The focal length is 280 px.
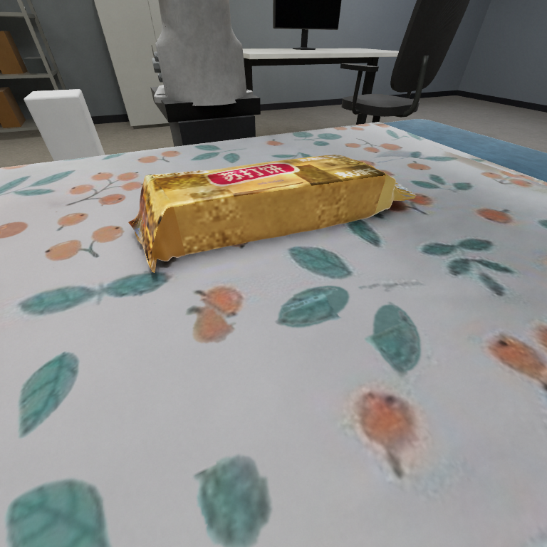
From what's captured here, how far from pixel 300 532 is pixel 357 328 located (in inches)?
3.39

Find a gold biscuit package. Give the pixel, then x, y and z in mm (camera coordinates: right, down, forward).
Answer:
[227, 211], at (-30, -41, 182)

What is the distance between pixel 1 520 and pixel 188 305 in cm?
9.9

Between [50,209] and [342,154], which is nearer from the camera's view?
[50,209]

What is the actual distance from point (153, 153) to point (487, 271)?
36.7 centimetres

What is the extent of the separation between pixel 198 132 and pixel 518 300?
510 millimetres

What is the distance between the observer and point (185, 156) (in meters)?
0.344

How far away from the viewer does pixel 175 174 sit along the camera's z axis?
20.2cm

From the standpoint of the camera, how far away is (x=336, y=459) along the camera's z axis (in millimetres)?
101

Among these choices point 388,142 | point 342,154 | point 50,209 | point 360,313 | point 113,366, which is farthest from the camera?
point 388,142

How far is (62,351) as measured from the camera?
0.134 metres

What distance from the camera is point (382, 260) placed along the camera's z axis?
19.0cm

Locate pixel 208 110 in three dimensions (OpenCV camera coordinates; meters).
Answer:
(-0.115, -0.288, 0.492)

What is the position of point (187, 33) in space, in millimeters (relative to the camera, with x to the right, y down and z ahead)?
(-132, -367, 429)

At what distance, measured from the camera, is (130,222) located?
0.204 metres

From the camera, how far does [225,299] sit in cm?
16.1

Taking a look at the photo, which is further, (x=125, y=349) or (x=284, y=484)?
(x=125, y=349)

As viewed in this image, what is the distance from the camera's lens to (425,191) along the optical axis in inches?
10.83
